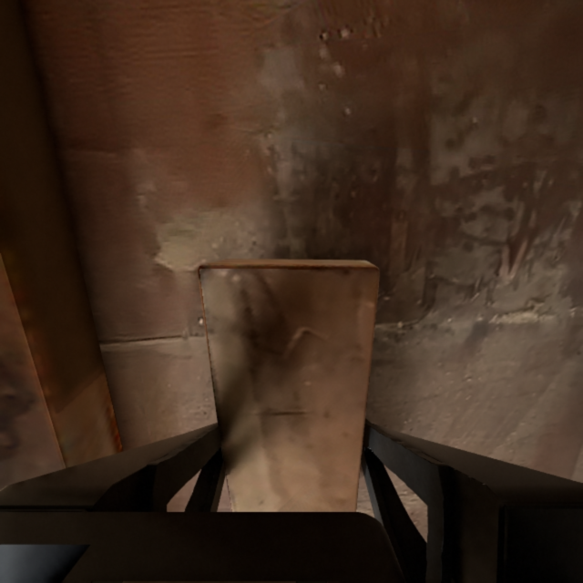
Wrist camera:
How far back from the lens is the wooden block at column 271, row 333? Reply in plain English.
The depth of the wooden block at column 271, row 333 is 8.2 centimeters.
Would you say pixel column 91, row 443 lies more than 30 centimeters from where the camera is? Yes or no?
no
How far back from the lens is pixel column 5, row 336? Reply in plain English.
Pixel column 5, row 336 appears at a camera distance of 8.7 centimeters.
Can you measure pixel column 5, row 336 to the wooden block at column 271, row 333? Reply in plain English.
The Euclidean distance from pixel column 5, row 336 to the wooden block at column 271, row 333 measures 10.0 centimeters.
How far does pixel column 50, row 398 lie from the point of view of this shot? Reply in plain English.
Pixel column 50, row 398 lies at roughly 9.6 centimeters from the camera.
Which is further off, pixel column 326, row 279 or pixel column 52, row 246? Reply in plain English.
In this photo, of pixel column 326, row 279 and pixel column 52, row 246, the more distant one is pixel column 52, row 246.
